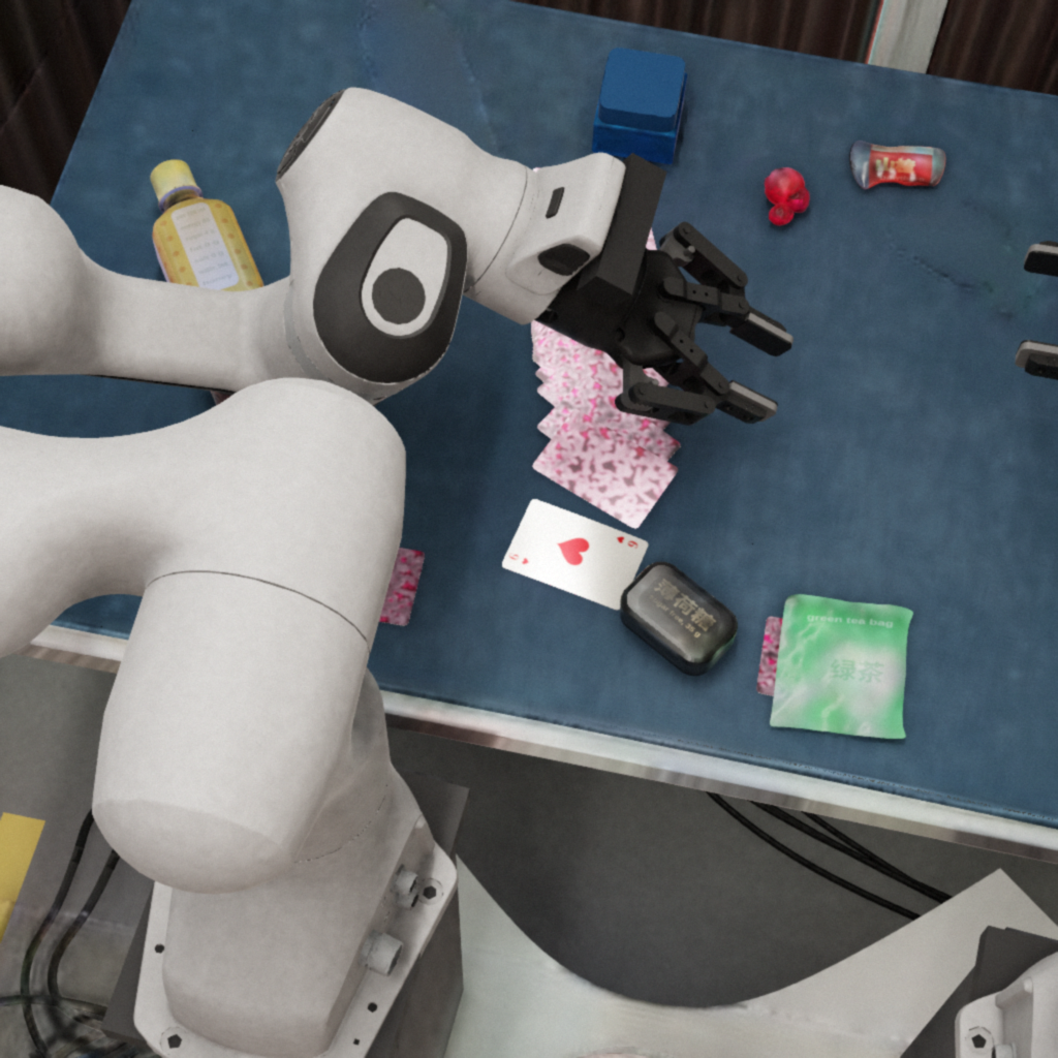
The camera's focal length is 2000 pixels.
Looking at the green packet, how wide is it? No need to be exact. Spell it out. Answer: eight centimetres
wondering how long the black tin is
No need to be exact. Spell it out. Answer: eight centimetres
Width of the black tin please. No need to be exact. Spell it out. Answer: five centimetres
